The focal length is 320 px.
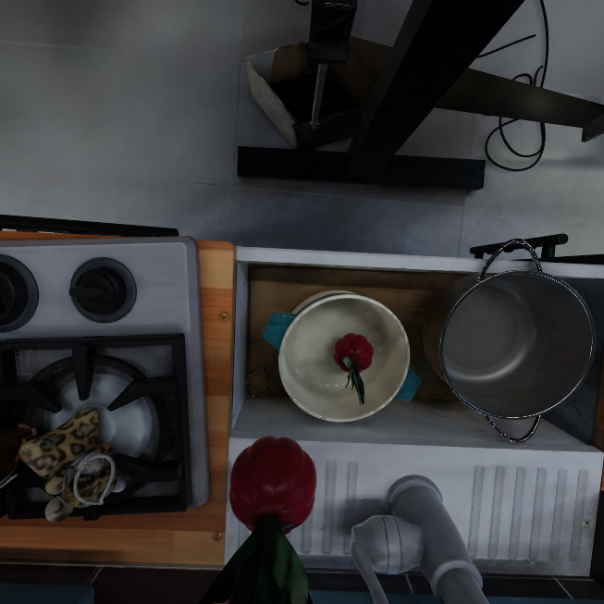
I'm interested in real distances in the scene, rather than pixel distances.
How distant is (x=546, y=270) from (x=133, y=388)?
1.146 feet

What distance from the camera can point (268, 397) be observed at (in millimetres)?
369

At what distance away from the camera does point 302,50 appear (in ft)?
2.23

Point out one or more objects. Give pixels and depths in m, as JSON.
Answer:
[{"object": "silver steel pot", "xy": [513, 347], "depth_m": 0.336}, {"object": "leopard plush toy", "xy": [65, 452], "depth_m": 0.214}, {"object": "gray faucet spout", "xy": [455, 594], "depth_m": 0.191}, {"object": "gray faucet lever", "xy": [386, 538], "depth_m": 0.223}, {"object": "radish", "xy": [281, 485], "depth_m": 0.136}]

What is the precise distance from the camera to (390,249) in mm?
837

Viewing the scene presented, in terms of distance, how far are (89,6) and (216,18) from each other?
30.8cm

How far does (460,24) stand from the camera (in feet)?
0.99

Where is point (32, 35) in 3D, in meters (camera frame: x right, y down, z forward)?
(-0.655, -0.648, 0.768)

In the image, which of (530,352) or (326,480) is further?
(530,352)

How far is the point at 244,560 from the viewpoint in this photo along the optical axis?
118 mm

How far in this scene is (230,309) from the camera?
0.865 ft

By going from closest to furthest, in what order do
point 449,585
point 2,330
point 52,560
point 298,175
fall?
1. point 449,585
2. point 2,330
3. point 52,560
4. point 298,175

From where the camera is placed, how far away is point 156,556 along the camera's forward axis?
0.28m

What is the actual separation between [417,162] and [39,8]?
3.244ft

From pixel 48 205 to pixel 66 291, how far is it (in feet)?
2.50

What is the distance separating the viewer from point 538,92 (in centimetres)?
38.3

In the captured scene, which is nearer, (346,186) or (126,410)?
(126,410)

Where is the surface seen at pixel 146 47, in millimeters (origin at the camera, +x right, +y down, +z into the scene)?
(-381, -625, 777)
